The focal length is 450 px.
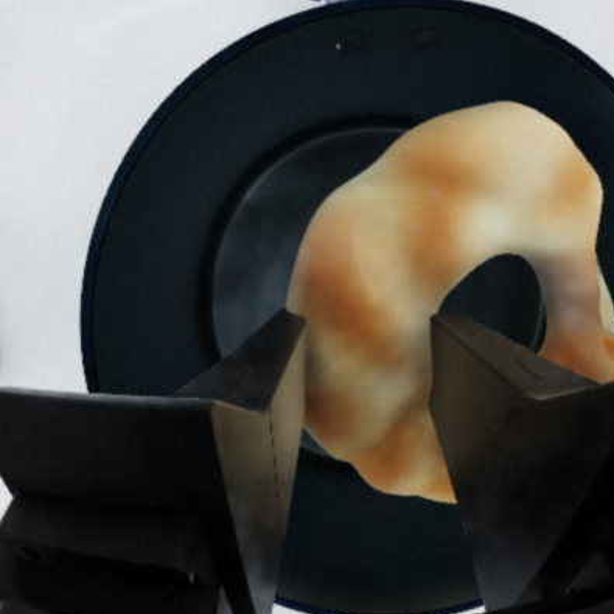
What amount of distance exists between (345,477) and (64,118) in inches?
8.05

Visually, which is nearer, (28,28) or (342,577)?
(342,577)

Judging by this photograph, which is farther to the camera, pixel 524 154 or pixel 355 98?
pixel 355 98

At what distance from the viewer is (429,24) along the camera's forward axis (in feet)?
0.306

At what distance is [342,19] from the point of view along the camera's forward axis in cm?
8.9

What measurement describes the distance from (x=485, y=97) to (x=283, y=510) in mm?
132

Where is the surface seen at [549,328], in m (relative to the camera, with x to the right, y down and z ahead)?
(0.064, 0.006, 0.108)

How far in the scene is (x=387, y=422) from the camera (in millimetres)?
95

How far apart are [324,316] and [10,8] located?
9.24 inches

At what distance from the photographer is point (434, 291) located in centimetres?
9.2

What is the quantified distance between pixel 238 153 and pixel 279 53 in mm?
53

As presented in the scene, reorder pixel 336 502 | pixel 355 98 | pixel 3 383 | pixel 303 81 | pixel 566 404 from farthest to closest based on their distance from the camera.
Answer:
pixel 3 383 → pixel 336 502 → pixel 355 98 → pixel 303 81 → pixel 566 404

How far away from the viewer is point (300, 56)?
4.06 inches

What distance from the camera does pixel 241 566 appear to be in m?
0.048

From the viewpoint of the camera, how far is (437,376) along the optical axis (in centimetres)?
9.1

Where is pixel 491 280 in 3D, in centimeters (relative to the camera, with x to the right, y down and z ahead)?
(7.7, -1.0, 17.7)

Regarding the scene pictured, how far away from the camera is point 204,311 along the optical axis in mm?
180
